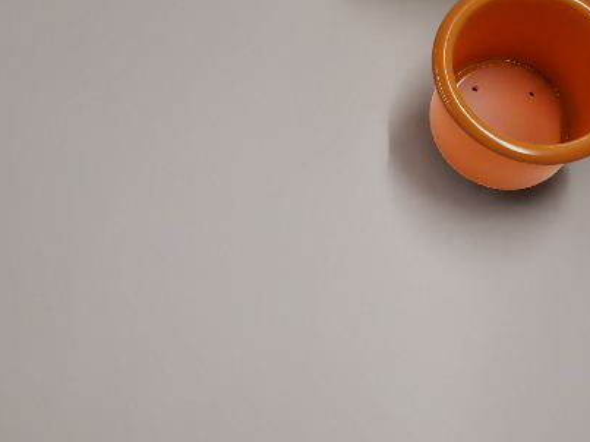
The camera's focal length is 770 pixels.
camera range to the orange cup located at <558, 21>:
19.8 centimetres
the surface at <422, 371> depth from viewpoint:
19.4 centimetres
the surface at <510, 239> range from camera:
20.6 centimetres
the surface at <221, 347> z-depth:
19.6 centimetres
